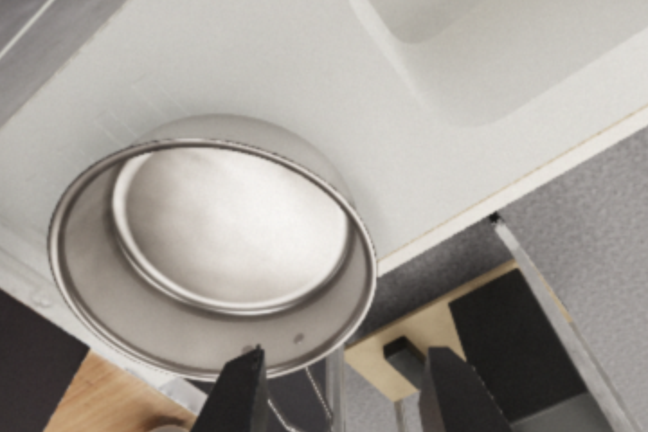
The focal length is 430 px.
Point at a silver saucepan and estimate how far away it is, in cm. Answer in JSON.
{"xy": [233, 231], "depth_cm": 15.6}
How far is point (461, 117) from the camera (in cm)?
14.4
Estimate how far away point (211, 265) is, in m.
0.164
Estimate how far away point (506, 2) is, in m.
0.194
